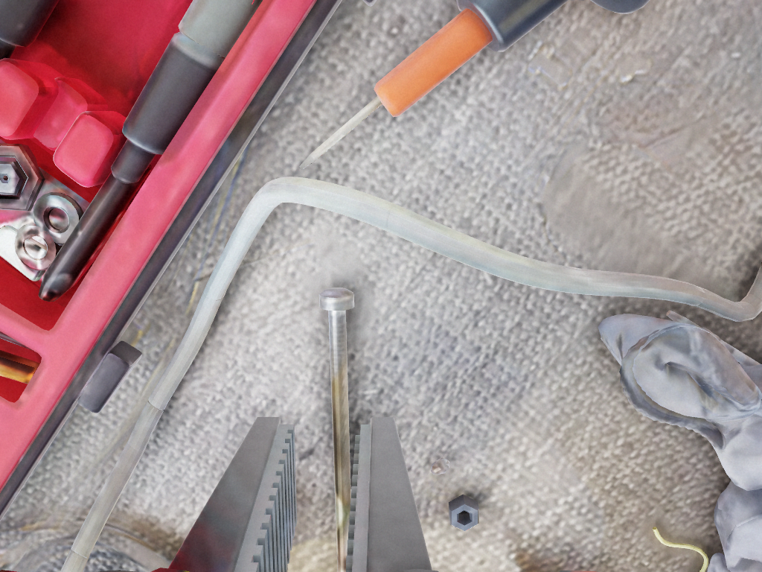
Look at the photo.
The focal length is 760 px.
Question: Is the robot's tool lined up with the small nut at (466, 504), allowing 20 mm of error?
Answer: no

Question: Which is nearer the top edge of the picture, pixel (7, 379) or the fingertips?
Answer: pixel (7, 379)

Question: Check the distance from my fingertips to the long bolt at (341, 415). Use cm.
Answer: 1.5 cm

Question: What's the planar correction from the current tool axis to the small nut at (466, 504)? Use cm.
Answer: 3.0 cm to the right / 1.3 cm down

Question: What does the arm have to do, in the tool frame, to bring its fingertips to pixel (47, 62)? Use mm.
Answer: 53 mm to the left / 81 mm up / 14 mm forward

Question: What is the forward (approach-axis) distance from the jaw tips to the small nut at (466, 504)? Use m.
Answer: 0.013 m

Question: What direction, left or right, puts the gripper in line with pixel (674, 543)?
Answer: right

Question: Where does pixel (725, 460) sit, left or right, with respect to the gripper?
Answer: right

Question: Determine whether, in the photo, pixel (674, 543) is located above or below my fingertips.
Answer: below

